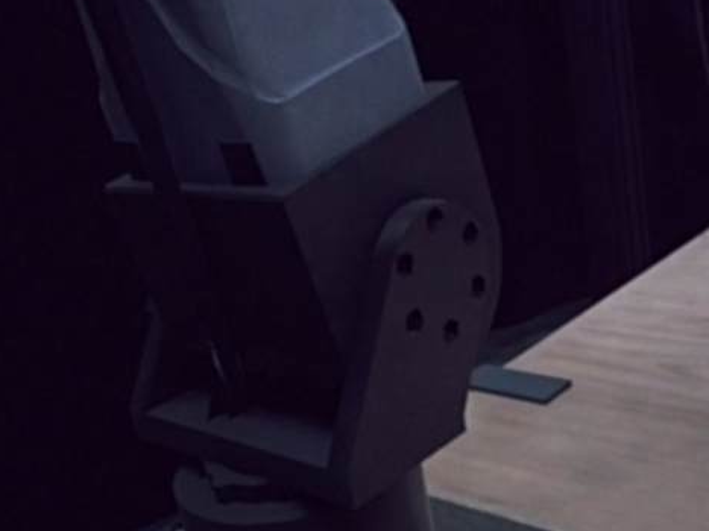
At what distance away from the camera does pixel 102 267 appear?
1.256 m

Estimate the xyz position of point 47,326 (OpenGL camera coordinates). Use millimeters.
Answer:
(-356, -71, -1240)

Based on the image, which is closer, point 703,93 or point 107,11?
point 107,11

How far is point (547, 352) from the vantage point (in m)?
0.480

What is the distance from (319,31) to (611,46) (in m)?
1.544

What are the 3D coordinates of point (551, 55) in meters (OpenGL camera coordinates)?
(0.334, 0.356, -1.732)

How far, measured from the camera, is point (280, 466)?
0.239 metres

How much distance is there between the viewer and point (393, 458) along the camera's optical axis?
9.11 inches

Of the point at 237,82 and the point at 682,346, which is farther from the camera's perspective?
the point at 682,346

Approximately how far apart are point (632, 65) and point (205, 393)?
1.561m

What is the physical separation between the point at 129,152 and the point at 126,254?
104.5cm

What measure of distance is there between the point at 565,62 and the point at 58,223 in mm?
918

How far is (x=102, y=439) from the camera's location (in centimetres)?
129.6

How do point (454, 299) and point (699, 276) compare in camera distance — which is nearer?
point (454, 299)

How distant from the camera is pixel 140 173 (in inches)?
9.83

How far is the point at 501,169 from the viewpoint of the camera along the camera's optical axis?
171.0 centimetres

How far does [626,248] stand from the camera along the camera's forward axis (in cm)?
174.4
